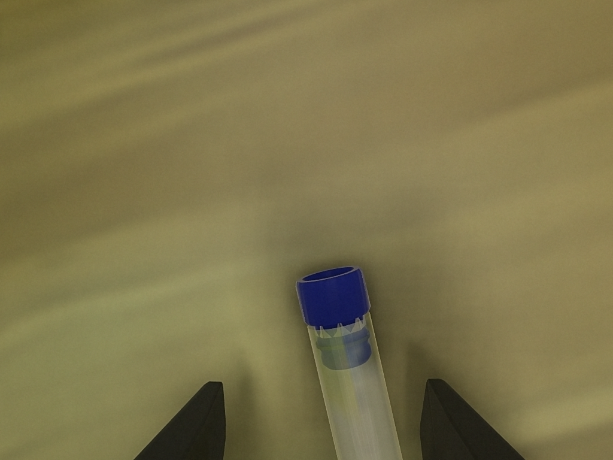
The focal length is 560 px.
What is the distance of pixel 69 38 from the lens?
0.455ft

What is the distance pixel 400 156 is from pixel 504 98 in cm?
2.9

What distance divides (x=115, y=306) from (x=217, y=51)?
69 mm

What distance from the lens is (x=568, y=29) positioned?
5.31 inches

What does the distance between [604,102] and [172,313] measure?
0.387 feet

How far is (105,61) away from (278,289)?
0.071 metres

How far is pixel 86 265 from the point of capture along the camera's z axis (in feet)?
0.465

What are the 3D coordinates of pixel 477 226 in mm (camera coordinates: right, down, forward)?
(42, -1, 138)

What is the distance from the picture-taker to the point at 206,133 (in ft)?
0.456

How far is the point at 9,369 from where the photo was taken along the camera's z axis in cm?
14.4

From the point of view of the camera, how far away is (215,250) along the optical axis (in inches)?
5.54

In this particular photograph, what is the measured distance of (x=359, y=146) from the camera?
0.453ft

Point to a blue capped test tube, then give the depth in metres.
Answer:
(373, 420), 0.126 metres

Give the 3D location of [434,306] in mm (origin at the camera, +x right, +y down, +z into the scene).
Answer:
(32, 19, 140)

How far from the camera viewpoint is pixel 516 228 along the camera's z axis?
138 millimetres
